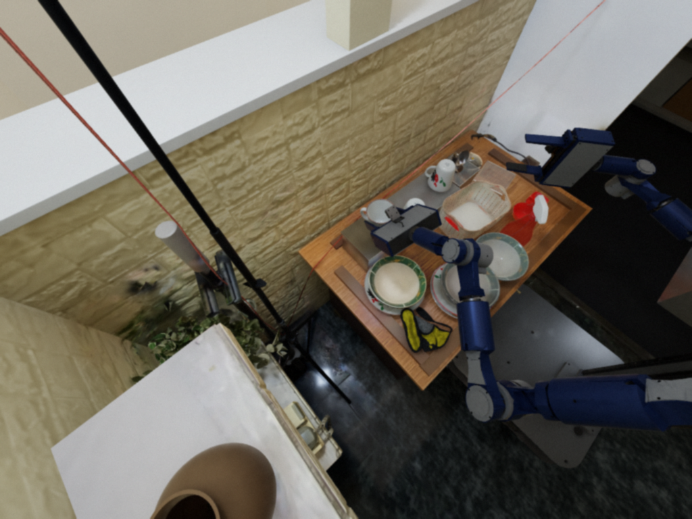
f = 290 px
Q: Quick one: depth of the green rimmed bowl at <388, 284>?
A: That's 95.0 cm.
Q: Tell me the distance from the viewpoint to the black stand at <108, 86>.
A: Its depth is about 29.0 cm.
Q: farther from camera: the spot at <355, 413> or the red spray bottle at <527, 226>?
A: The spot at <355, 413> is deeper.
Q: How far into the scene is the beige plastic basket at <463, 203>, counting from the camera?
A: I'd say 111.7 cm.
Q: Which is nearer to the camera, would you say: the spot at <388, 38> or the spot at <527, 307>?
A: It looks like the spot at <388, 38> is nearer.
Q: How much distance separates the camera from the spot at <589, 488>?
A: Estimated at 128.8 cm.
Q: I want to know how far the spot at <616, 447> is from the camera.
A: Looks like 136.0 cm.
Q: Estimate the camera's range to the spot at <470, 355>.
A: It's 54.7 cm away.
